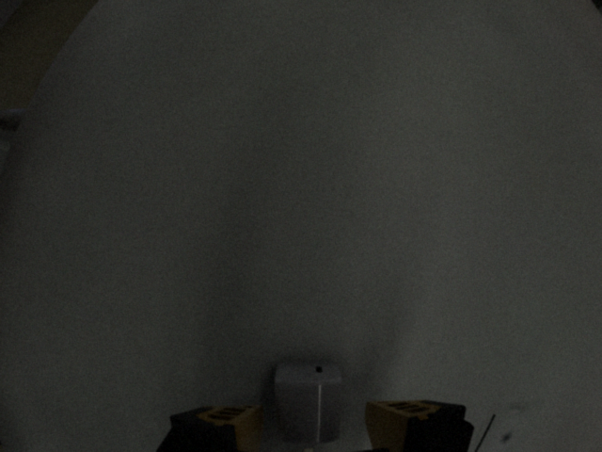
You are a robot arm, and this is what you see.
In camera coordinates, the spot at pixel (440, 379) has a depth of 15.1cm.
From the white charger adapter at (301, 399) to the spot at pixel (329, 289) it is 6.7cm.
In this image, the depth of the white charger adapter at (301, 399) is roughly 12.0cm.
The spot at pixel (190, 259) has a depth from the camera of 16.2cm.
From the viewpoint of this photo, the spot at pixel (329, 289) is 16.0cm away.
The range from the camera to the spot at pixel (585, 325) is 15.3cm.
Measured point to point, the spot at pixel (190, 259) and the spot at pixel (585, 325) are 37.2cm apart.
